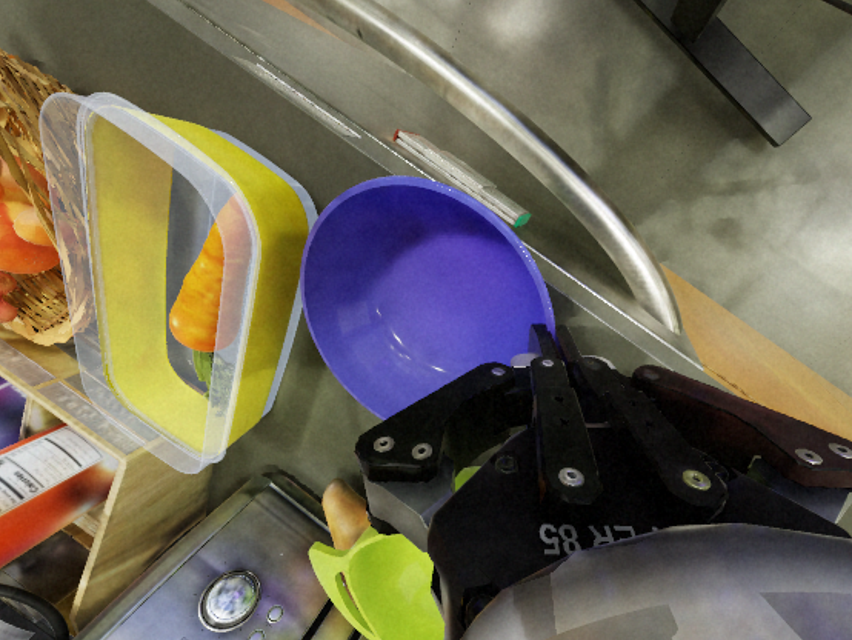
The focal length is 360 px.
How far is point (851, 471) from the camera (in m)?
0.08
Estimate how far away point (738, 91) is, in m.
0.69
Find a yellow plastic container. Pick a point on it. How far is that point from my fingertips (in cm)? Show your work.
Where the fingertips would meet: at (546, 344), depth ≈ 17.1 cm
Yellow plastic container: at (120, 166), depth ≈ 20.0 cm
Forward = object depth - fingertip depth = 20.0 - 17.1 = 2.9 cm
Right of the fingertips ≈ -23.2 cm
Down from the fingertips ≈ -10.1 cm
Total distance = √(forward² + right² + down²) = √(2.9² + (-23.2)² + (-10.1)²) = 25.5 cm
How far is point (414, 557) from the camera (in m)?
0.28
